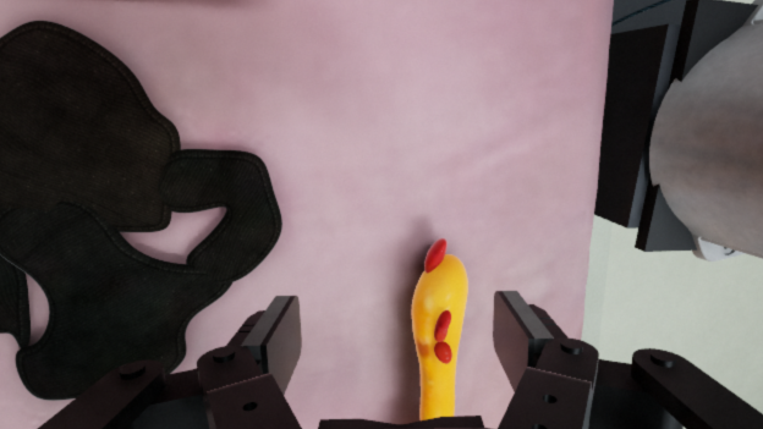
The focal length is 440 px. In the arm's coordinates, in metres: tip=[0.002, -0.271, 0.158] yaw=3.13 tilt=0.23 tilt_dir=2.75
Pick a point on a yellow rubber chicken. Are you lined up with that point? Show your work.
Yellow rubber chicken: pixel (434, 339)
Going straight down, the gripper lands at: (351, 217)
Gap right in the picture ≈ 0.040 m
Gap up in the picture ≈ -0.064 m
Picture right, in the arm's axes = (cos(yaw), sin(yaw)) = (cos(3.13), sin(3.13)) = (-1.000, 0.012)
Picture up, in the arm's axes = (-sin(yaw), cos(yaw)) = (-0.012, -1.000)
Move = gap right · picture right + gap up · picture up = 0.040 · (-1.000, 0.012) + (-0.064) · (-0.012, -1.000) = (-0.039, 0.064) m
New position = tip + move = (0.002, -0.271) + (-0.039, 0.064) = (-0.037, -0.207) m
Length of the move = √((-0.039)² + 0.064²) = 0.075 m
Lined up (within 0.02 m)? 0.075 ≥ 0.02, so no
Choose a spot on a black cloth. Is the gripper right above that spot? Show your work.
Black cloth: pixel (31, 135)
Going straight down, the gripper lands at: (351, 217)
Gap right in the picture ≈ -0.153 m
Gap up in the picture ≈ 0.058 m
Picture right, in the arm's axes = (cos(yaw), sin(yaw)) = (cos(3.13), sin(3.13)) = (-1.000, 0.012)
Picture up, in the arm's axes = (-sin(yaw), cos(yaw)) = (-0.012, -1.000)
Move = gap right · picture right + gap up · picture up = -0.153 · (-1.000, 0.012) + 0.058 · (-0.012, -1.000) = (0.152, -0.060) m
New position = tip + move = (0.002, -0.271) + (0.152, -0.060) = (0.154, -0.331) m
Length of the move = √(0.152² + (-0.060)²) = 0.163 m
Lined up (within 0.02 m)? 0.163 ≥ 0.02, so no
